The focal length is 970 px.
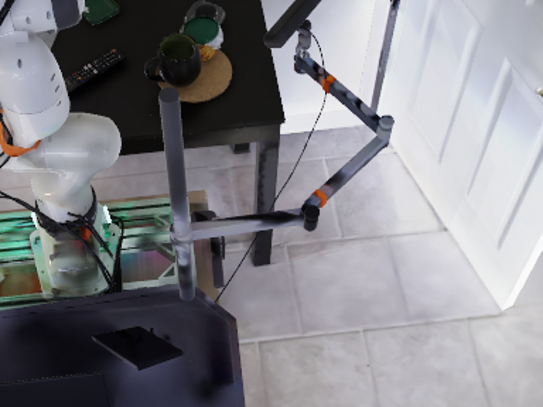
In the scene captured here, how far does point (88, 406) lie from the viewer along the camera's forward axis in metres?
1.747

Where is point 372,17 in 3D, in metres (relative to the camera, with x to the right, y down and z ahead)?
(0.292, -0.537, 2.805)

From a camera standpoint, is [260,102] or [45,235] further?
[260,102]

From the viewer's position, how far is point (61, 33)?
2427mm

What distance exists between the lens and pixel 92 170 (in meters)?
1.779

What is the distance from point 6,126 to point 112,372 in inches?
19.60

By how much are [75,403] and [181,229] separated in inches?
14.89

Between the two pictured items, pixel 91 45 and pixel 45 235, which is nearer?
pixel 45 235

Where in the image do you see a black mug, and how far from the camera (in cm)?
(176, 67), 224.9 cm

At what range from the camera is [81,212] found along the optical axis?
75.47 inches

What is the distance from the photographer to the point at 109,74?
2362 mm

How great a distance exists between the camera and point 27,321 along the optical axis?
1.862m

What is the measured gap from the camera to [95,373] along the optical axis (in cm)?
169.2

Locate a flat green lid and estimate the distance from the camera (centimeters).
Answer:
(99,12), 246.2 centimeters

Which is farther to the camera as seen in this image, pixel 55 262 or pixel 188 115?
pixel 188 115

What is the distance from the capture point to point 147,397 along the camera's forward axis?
178.7cm

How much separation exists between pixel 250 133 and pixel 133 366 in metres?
0.752

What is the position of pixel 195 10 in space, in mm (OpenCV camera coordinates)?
(-188, -480, 2421)

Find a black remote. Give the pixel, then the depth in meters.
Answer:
(108, 64), 2.348 meters

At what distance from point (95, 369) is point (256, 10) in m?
1.090
